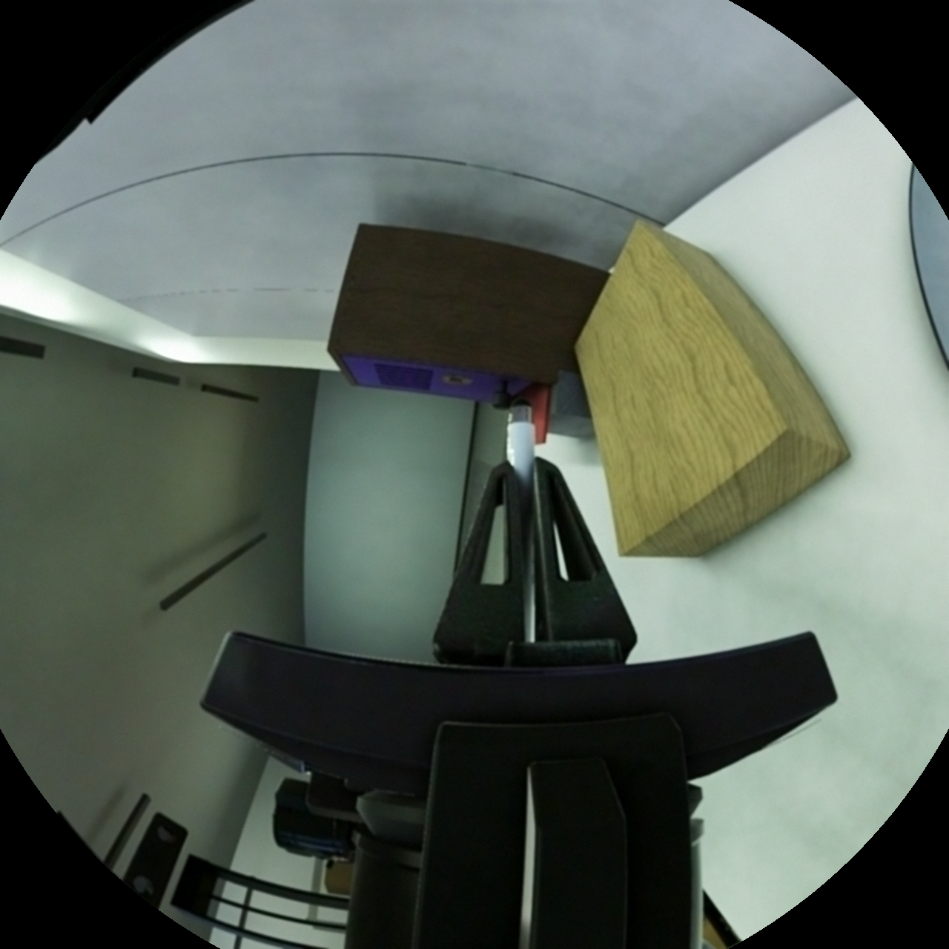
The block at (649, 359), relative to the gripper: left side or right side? Right
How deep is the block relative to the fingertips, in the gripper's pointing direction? 5.2 inches
